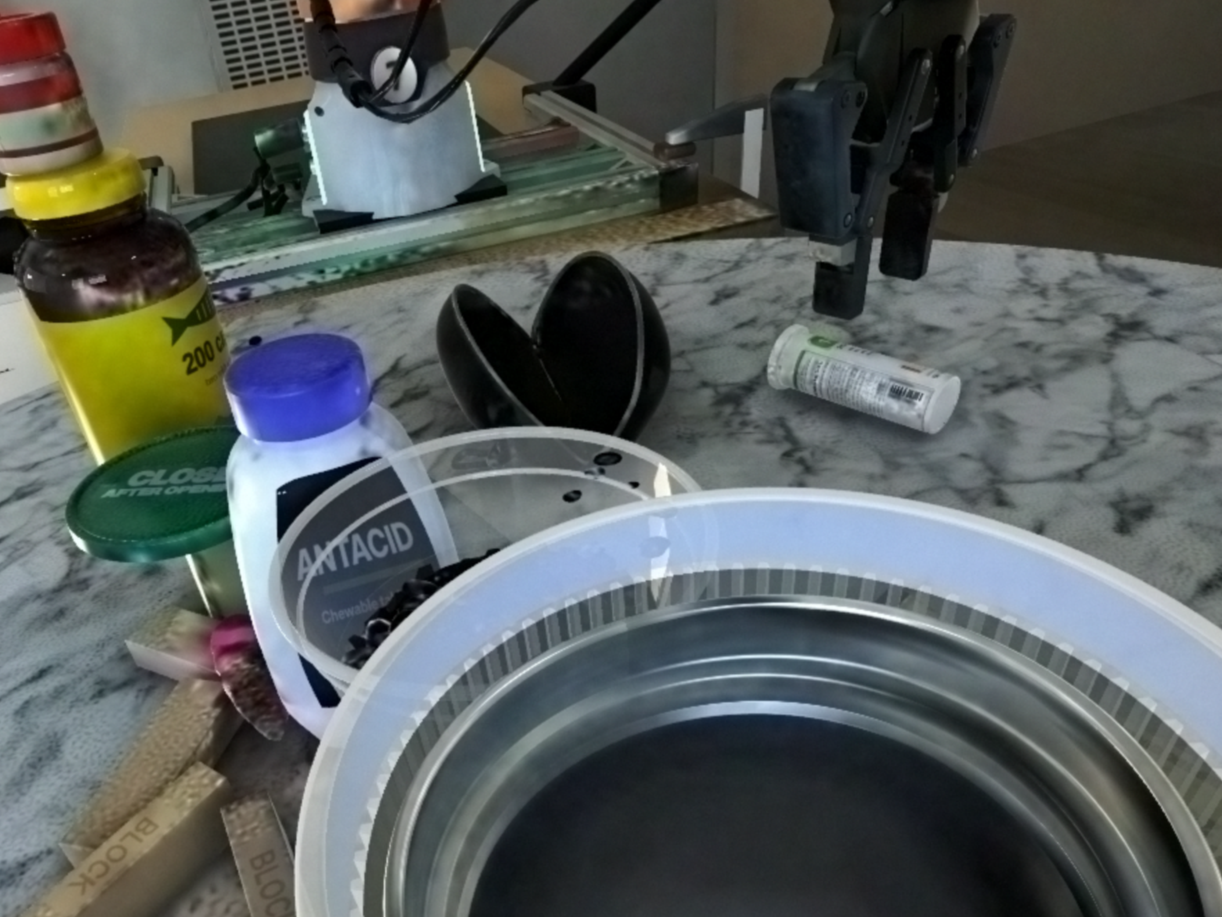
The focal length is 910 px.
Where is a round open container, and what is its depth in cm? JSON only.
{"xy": [994, 892], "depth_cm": 14.1}
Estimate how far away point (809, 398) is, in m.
0.479
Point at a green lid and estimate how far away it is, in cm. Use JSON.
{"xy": [143, 488], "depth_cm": 35.1}
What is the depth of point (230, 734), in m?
0.332
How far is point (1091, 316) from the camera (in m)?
0.512
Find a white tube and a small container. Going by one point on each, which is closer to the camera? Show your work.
White tube: at (919, 399), depth: about 42.3 cm
Small container: at (24, 103), depth: about 36.6 cm
Comparison: 36.6 < 42.3
Answer: small container
